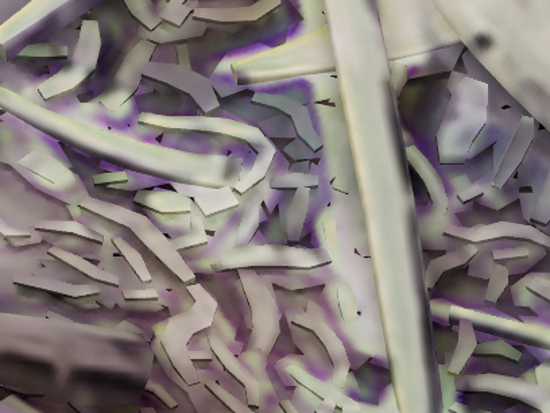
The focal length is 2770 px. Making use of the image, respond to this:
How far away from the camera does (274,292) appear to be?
0.591m

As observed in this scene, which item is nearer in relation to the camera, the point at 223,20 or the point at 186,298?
the point at 186,298

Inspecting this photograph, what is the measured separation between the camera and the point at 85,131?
24.42 inches

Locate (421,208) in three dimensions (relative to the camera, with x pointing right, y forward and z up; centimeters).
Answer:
(3.2, 60.4, 0.0)

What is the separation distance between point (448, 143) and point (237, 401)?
0.094m

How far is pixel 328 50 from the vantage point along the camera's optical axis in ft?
2.061

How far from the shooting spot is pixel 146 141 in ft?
2.045

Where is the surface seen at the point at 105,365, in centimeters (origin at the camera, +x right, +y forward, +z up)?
(-3.3, 54.2, -3.1)

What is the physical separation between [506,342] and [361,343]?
0.099 feet

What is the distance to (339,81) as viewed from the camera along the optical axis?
0.614 meters

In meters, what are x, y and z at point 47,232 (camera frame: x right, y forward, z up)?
(-0.049, 0.600, -0.006)

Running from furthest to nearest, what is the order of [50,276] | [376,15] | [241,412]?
[376,15]
[50,276]
[241,412]

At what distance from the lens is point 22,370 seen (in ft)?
1.728

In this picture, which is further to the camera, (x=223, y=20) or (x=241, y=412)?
(x=223, y=20)

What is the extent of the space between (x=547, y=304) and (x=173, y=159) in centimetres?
9.2

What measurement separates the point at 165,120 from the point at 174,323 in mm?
66

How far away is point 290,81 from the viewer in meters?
0.626

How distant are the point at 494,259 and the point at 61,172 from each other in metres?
0.099

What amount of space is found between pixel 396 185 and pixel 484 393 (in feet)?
0.178

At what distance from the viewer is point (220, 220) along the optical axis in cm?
60.9

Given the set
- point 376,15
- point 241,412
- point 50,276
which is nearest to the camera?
point 241,412

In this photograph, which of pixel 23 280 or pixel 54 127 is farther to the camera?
pixel 54 127

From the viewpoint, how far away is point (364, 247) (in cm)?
59.9
